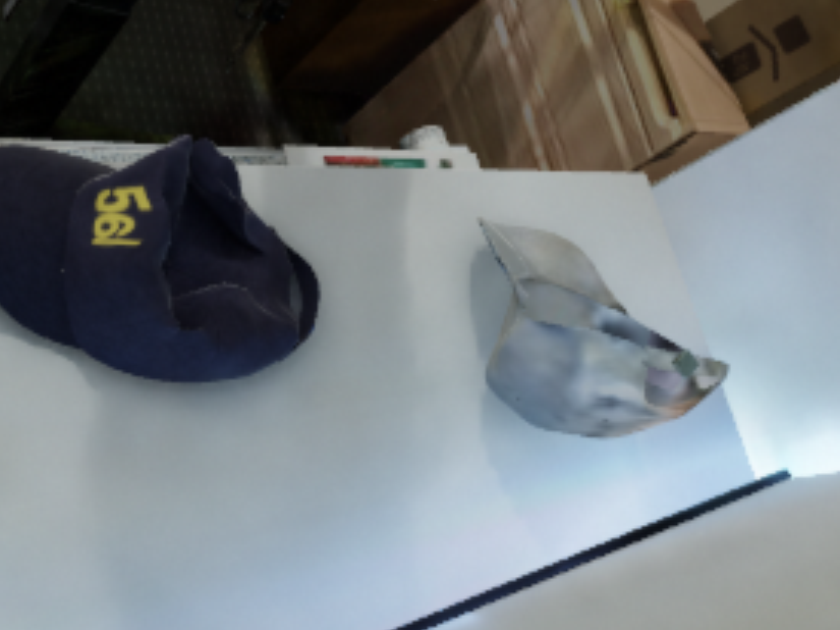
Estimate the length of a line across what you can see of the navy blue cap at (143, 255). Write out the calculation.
Physical span ~ 16.0 cm
Edges: (138, 159), (150, 378)
Apparent span = sqrt((150 - 138)**2 + (378 - 159)**2) = 219 px
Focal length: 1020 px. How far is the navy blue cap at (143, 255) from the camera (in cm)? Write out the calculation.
Depth = focal length * physical span / apparent span = 1020 * 16.0 / 219 = 74.5 cm
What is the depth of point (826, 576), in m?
0.44
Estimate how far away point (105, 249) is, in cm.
70.7
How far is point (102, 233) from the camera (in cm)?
71.6
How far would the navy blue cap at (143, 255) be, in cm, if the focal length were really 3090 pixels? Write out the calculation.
Depth = focal length * physical span / apparent span = 3090 * 16.0 / 219 = 225.8 cm
